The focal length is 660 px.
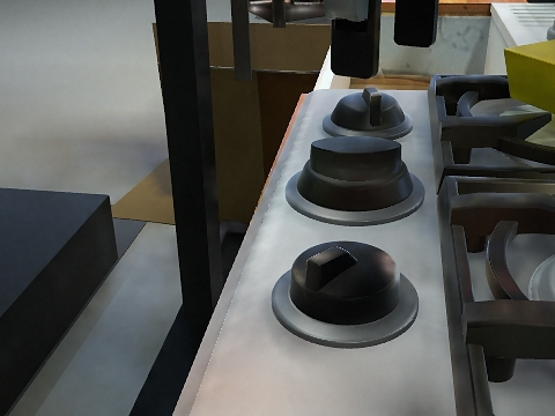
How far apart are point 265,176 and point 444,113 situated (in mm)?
986

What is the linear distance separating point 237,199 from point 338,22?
1074 millimetres

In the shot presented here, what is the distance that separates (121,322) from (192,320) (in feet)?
0.49

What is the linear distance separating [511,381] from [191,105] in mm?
773

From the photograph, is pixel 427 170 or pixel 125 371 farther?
pixel 125 371

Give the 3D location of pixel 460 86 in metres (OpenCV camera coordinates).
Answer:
(0.099, -0.066, 0.356)

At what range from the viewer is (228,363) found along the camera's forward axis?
193mm

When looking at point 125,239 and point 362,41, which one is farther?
point 125,239

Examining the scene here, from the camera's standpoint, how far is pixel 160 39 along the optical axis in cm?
87.4

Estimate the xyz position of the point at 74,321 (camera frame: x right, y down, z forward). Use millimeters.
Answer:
(-357, 201, 1152)

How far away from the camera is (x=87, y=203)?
4.050ft

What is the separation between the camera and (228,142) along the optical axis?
129.6 cm

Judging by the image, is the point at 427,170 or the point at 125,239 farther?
the point at 125,239

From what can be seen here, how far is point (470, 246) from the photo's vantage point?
0.24 metres

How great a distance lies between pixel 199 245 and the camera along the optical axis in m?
1.01

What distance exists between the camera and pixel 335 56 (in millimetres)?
303

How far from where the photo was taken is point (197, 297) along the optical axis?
1.06 metres

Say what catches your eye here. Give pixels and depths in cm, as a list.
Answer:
- stove knob (365,175): 26.9 cm
- yellow block (544,67): 30.2 cm
